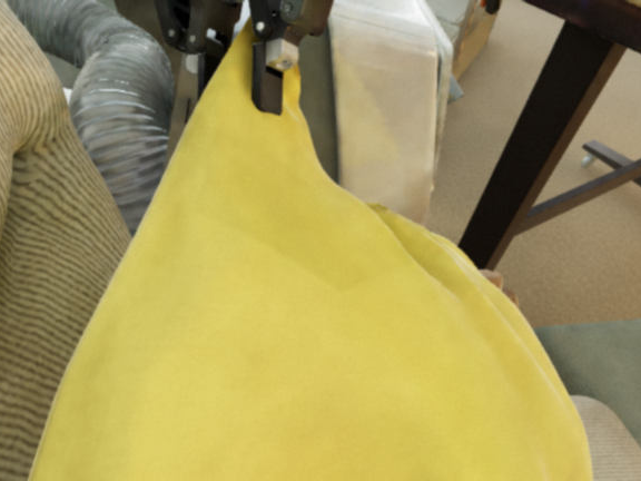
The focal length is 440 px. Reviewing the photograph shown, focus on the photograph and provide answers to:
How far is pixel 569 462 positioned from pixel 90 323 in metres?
0.242

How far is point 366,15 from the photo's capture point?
14.10 inches

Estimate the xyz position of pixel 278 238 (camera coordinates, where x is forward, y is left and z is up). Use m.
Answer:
(0.200, 0.019, 0.001)

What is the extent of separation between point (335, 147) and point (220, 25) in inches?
7.65

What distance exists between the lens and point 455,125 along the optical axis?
1.921 metres

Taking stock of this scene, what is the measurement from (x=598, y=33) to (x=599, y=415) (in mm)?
534

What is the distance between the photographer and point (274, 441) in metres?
0.150

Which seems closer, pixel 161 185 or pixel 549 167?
pixel 161 185

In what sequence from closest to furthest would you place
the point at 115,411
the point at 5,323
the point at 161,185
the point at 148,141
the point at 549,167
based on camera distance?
the point at 115,411 < the point at 161,185 < the point at 5,323 < the point at 148,141 < the point at 549,167

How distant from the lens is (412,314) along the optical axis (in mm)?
212

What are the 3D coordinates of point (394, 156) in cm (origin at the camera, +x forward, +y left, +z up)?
(45.1, -7.6, 8.6)

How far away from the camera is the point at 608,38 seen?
0.629 metres

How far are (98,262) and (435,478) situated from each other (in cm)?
24.5

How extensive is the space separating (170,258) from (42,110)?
151 millimetres

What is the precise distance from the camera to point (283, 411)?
15.5cm

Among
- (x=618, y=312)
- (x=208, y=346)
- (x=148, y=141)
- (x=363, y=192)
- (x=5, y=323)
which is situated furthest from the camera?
(x=618, y=312)

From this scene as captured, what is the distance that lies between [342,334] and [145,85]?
55.0cm

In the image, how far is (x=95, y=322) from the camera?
161 millimetres

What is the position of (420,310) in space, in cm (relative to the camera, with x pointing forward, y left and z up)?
(21.8, -4.9, -3.4)

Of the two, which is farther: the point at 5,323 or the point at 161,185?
the point at 5,323

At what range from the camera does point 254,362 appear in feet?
0.526

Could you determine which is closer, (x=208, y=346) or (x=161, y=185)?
(x=208, y=346)

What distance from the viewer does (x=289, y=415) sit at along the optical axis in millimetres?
156
